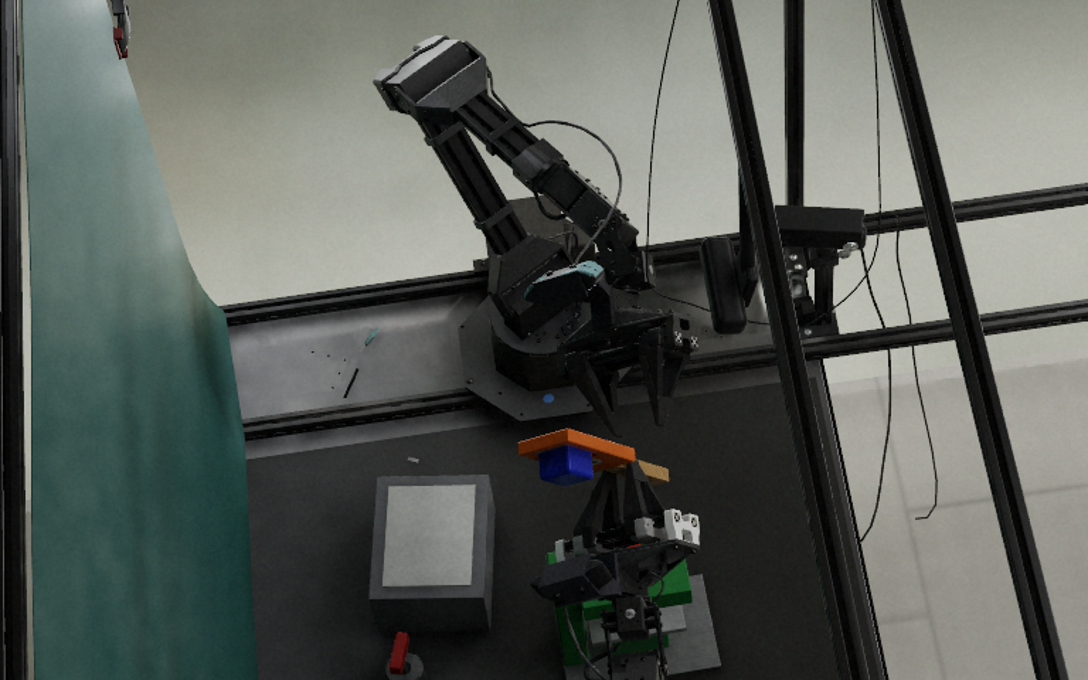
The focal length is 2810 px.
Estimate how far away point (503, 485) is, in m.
3.305
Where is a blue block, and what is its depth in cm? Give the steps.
Position in the image: (565, 471)
Edges: (539, 468), (591, 463)
Apparent size = sqrt((591 - 539)**2 + (468 - 463)**2) = 52 px
True size ~ 5.2 cm
Depth = focal length * true size / apparent size = 2810 * 5.2 / 52 = 281.0 cm
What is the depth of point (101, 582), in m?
2.407
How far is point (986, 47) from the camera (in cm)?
357.8
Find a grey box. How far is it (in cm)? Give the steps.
Position in the image: (390, 609)
Edges: (432, 476), (432, 631)
Apparent size = 631 - 476 = 155 px
True size ~ 17.8 cm
Depth = focal length * true size / apparent size = 2810 * 17.8 / 155 = 322.7 cm
